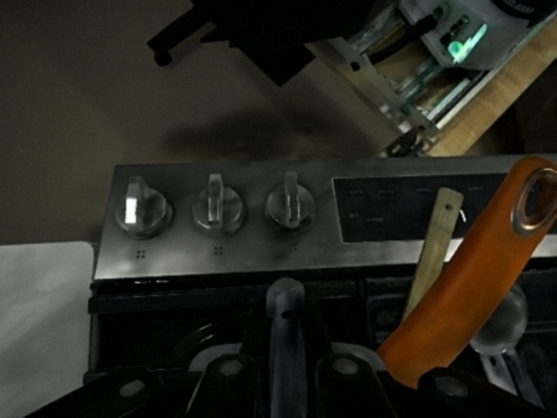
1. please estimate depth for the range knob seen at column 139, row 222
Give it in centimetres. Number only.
29
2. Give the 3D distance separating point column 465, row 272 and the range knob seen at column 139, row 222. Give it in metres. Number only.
0.27
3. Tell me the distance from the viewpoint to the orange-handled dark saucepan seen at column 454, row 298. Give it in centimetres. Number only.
14
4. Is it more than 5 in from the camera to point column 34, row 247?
yes
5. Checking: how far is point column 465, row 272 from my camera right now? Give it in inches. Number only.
6
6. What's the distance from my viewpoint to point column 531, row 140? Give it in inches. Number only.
48
